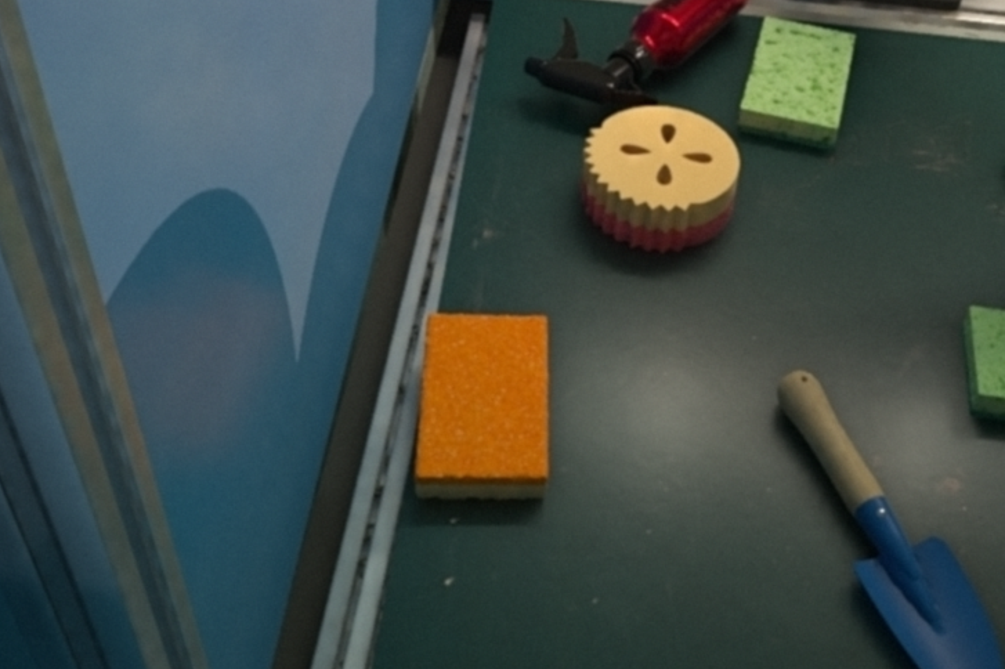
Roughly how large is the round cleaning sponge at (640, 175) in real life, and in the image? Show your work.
Physical size ≈ 9.9 cm
Endpoints: (582, 166), (735, 190)
Size in the image = √((735 - 582)² + (190 - 166)²) = 155 px
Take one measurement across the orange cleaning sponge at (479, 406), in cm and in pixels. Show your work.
Physical size ≈ 6.8 cm
Endpoints: (420, 406), (547, 406)
Size in the image = 547 - 420 = 127 px
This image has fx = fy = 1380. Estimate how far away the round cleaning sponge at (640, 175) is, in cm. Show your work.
Distance = focal length × physical size / size in the image = 1380 × 9.9 / 155 = 88.1 cm
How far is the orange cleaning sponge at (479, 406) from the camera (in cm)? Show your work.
Distance = focal length × physical size / size in the image = 1380 × 6.8 / 127 = 73.9 cm
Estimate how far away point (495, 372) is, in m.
0.766
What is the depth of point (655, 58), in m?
0.978
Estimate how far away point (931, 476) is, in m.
0.770
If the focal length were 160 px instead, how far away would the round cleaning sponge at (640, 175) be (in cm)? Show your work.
Distance = focal length × physical size / size in the image = 160 × 9.9 / 155 = 10.2 cm
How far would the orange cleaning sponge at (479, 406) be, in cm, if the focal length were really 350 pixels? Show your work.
Distance = focal length × physical size / size in the image = 350 × 6.8 / 127 = 18.7 cm
